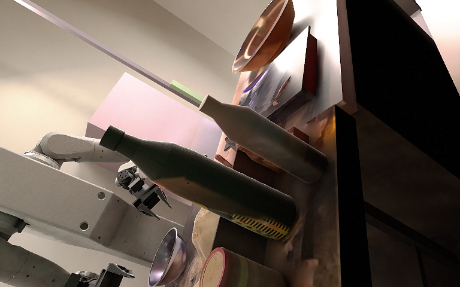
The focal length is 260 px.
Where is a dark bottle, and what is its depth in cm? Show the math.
Position in the image: (221, 193)
Edges: (119, 141), (293, 224)
Size in pixels = sqrt((293 - 119)**2 + (224 - 141)**2) = 193 px
Actual size ~ 30.7 cm
Distance = focal length * actual size / size in pixels = 260 * 30.7 / 193 = 41.4 cm
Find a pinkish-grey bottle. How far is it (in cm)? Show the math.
Position in the image: (265, 139)
Edges: (202, 100), (323, 175)
Size in pixels = sqrt((323 - 202)**2 + (175 - 100)**2) = 142 px
Actual size ~ 23.6 cm
Distance = focal length * actual size / size in pixels = 260 * 23.6 / 142 = 43.2 cm
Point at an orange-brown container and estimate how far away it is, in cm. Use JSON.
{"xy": [250, 58], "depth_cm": 94.8}
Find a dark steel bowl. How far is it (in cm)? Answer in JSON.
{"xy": [171, 262], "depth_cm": 75.6}
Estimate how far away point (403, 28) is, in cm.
114.3
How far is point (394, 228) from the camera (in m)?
0.76
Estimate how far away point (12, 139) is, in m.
1.96
